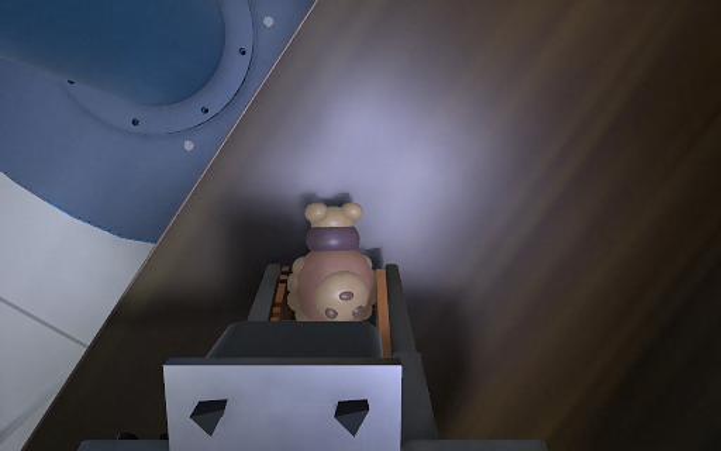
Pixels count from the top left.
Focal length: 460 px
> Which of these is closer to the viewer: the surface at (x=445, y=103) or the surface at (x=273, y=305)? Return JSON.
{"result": "surface at (x=273, y=305)"}
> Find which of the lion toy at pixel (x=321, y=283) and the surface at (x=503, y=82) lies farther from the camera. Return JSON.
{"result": "surface at (x=503, y=82)"}
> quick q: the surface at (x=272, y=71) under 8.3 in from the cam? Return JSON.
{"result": true}
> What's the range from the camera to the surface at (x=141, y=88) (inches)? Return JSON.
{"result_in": 18.3}
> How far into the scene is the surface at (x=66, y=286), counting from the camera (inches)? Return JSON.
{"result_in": 34.9}
